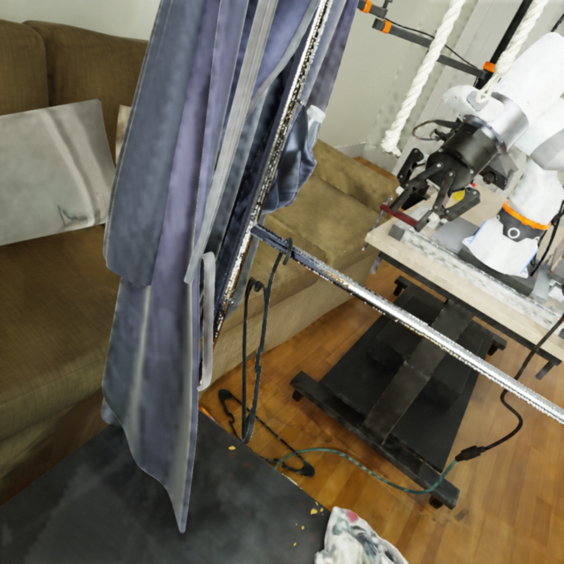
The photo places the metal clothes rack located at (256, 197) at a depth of 68.9 cm.
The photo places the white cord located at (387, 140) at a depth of 46.7 cm.
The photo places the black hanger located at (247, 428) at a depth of 65.6 cm.
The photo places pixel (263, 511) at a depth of 80.1 cm.
